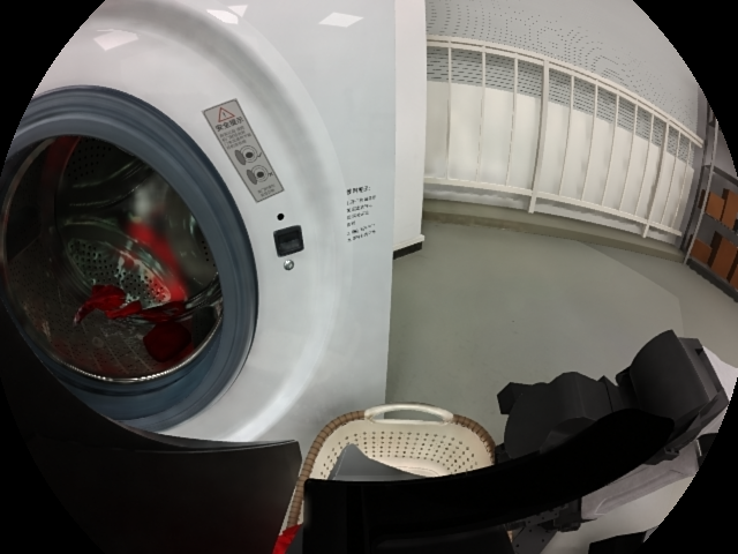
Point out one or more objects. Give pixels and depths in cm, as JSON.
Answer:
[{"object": "red clothes", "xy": [171, 334], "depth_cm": 41.6}]

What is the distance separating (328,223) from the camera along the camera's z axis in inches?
8.20

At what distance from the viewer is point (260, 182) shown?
0.173m

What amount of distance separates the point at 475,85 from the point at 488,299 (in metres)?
1.396

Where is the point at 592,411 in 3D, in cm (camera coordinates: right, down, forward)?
(13.1, 7.9, 10.1)

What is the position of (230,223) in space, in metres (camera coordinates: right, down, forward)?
(-0.101, -0.039, 0.171)

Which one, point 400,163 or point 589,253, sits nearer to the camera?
point 400,163

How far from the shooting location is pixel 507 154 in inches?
58.73

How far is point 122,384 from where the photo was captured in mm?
220

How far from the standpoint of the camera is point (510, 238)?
1381 mm

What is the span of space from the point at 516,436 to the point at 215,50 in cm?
32.7

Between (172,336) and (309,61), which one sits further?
(172,336)

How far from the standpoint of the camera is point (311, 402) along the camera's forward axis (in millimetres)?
299

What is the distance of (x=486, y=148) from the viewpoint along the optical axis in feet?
4.947

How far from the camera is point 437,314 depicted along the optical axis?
847mm

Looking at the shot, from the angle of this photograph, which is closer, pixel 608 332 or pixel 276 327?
pixel 276 327

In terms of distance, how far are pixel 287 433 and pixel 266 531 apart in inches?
12.20

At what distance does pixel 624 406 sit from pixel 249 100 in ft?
1.106
